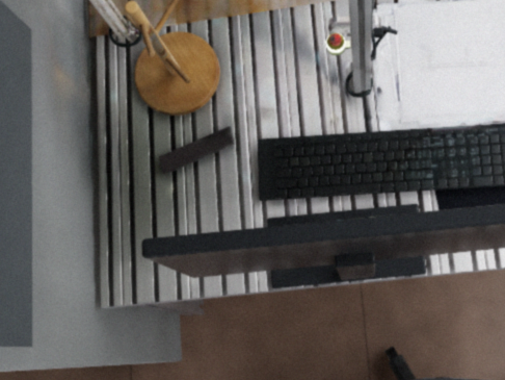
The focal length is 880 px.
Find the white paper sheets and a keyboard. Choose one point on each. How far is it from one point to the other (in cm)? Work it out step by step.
White paper sheets: pixel (488, 78), depth ≈ 161.3 cm
Keyboard: pixel (276, 165), depth ≈ 157.7 cm
Gap in the image plane ≈ 41.7 cm
Depth gap = 161.3 - 157.7 = 3.6 cm
Distance = √(gap in the image plane² + depth gap²) = √(41.7² + 3.6²) = 41.9 cm
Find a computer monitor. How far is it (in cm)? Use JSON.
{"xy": [315, 261], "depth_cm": 136.0}
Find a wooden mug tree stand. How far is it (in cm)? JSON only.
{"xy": [183, 68], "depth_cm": 164.1}
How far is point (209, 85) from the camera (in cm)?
162.9
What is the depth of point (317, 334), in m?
2.23
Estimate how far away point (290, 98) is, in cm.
163.4
